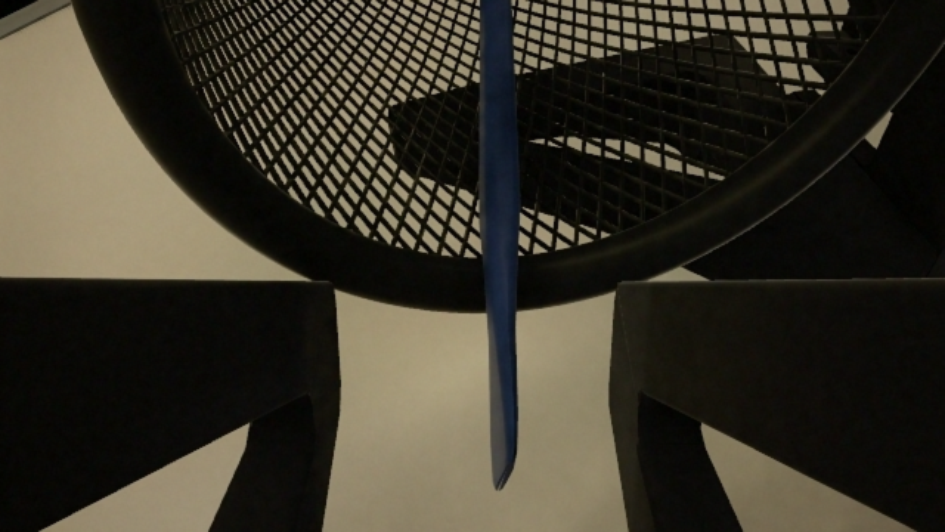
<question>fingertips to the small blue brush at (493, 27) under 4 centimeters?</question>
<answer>Nope.</answer>
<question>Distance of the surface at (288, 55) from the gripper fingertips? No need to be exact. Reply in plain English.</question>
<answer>Right now, the surface at (288, 55) is 6 centimeters from the gripper tips.</answer>
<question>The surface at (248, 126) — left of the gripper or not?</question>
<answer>Yep.</answer>
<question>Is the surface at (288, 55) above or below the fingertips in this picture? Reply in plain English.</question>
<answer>In the picture, the surface at (288, 55) is above the fingertips.</answer>
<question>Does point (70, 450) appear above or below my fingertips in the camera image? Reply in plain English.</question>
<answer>Point (70, 450) appears below the fingertips in the camera image.</answer>
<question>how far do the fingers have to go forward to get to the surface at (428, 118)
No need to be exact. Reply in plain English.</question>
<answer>The forward distance from the fingertips along the approach axis to the surface at (428, 118) is 5 centimeters.</answer>
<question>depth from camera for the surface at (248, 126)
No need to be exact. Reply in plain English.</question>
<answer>From the lens, the surface at (248, 126) is about 9 centimeters away.</answer>
